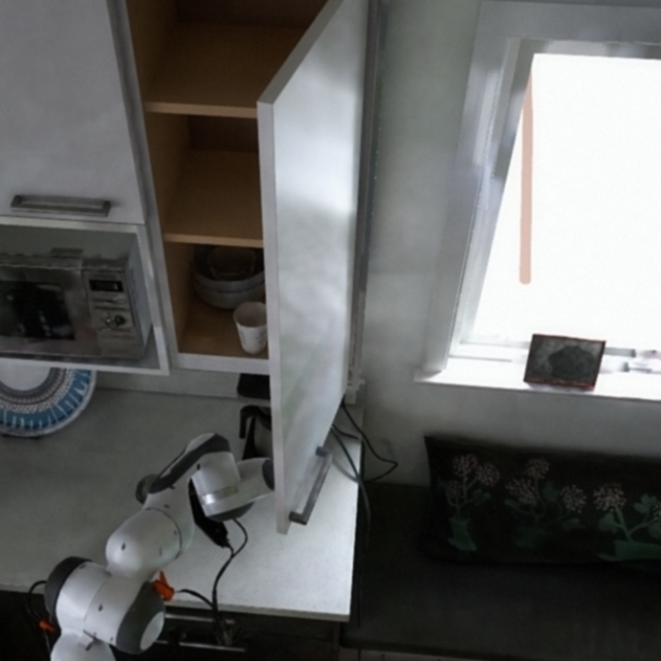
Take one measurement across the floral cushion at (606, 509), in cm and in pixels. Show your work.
Physical span ≈ 30.5 cm
Opposite edges: (601, 562), (612, 458)
Apparent span = √((612 − 601)² + (562 − 458)²) = 105 px
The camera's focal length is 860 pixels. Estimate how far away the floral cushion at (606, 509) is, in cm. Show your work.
Distance from the camera = focal length × physical span / apparent span = 860 × 30.5 / 105 = 249.8 cm
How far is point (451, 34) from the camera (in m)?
1.648
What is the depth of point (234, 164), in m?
1.795
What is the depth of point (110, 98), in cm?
138.8
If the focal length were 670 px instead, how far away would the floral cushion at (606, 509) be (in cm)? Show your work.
Distance from the camera = focal length × physical span / apparent span = 670 × 30.5 / 105 = 194.6 cm
